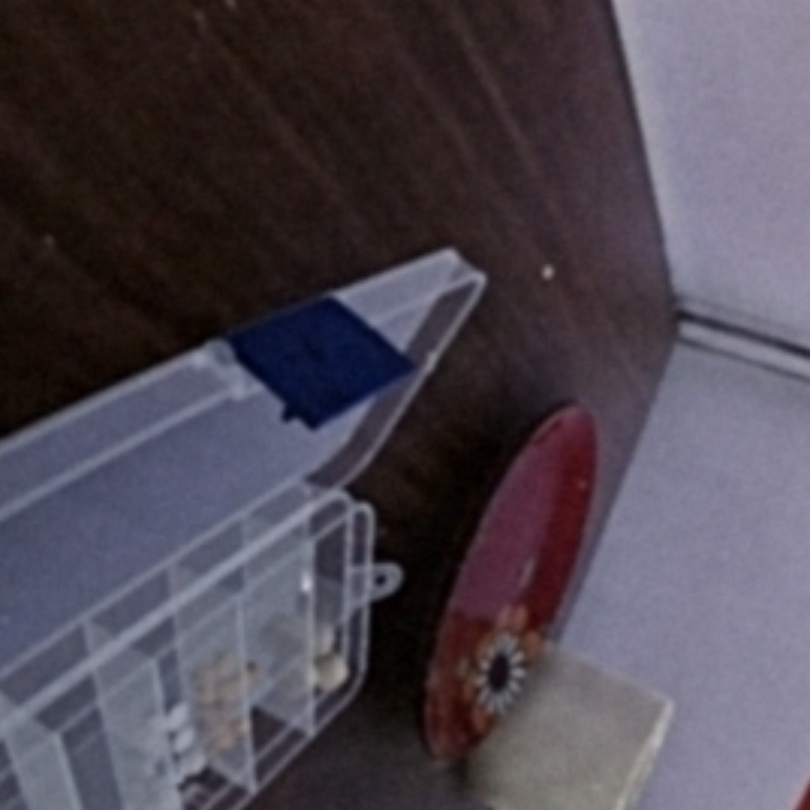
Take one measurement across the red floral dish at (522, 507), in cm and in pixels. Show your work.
Actual size ≈ 15.2 cm
Opposite edges: (430, 760), (574, 399)
Apparent size = √((574 - 430)² + (760 - 399)²) = 389 px
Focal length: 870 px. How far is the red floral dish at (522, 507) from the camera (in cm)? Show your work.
Depth = focal length · actual size / apparent size = 870 · 15.2 / 389 = 34.0 cm
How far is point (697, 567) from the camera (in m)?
0.616
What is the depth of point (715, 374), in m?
0.643
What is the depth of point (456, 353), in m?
0.275
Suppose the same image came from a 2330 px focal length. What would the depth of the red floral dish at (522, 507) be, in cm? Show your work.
Depth = focal length · actual size / apparent size = 2330 · 15.2 / 389 = 91.0 cm
